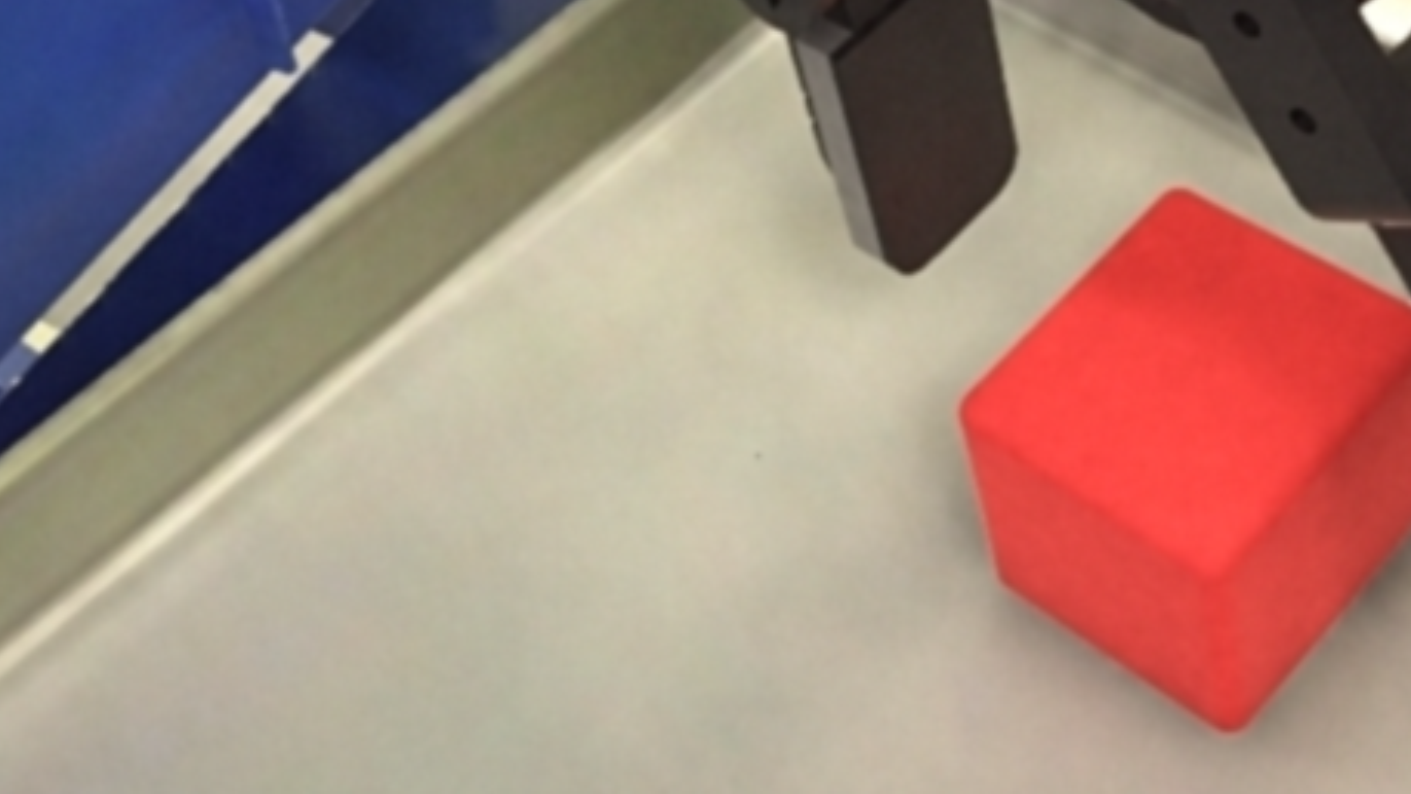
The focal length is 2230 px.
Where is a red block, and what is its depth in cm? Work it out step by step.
Location: (1227, 375)
Edge pixels: (1056, 620), (1346, 272)
Apparent size = √((1346 - 1056)² + (620 - 272)²) = 453 px
Actual size ≈ 5.2 cm
Distance = focal length · actual size / apparent size = 2230 · 5.2 / 453 = 25.6 cm
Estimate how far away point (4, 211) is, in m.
0.328
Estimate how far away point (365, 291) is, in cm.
30.8
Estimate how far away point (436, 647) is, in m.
0.276
